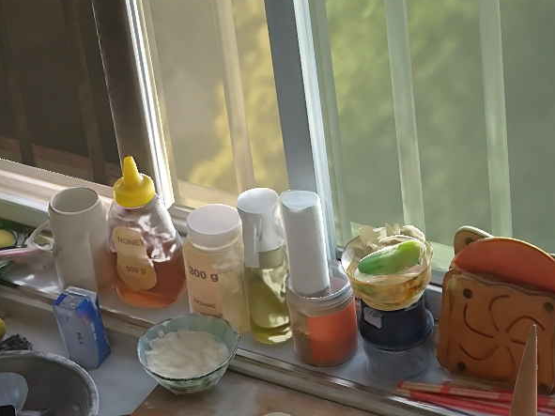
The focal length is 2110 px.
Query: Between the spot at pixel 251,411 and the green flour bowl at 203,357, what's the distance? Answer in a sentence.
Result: The direct distance between the spot at pixel 251,411 and the green flour bowl at 203,357 works out to 0.10 meters.
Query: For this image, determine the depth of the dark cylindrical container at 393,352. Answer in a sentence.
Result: The distance between the camera and the dark cylindrical container at 393,352 comes out to 2.59 meters.
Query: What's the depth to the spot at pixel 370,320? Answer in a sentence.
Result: The image puts the spot at pixel 370,320 at a depth of 2.58 meters.
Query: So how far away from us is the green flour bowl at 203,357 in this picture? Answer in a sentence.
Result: Relative to the camera, the green flour bowl at 203,357 sits at a depth of 2.68 meters.
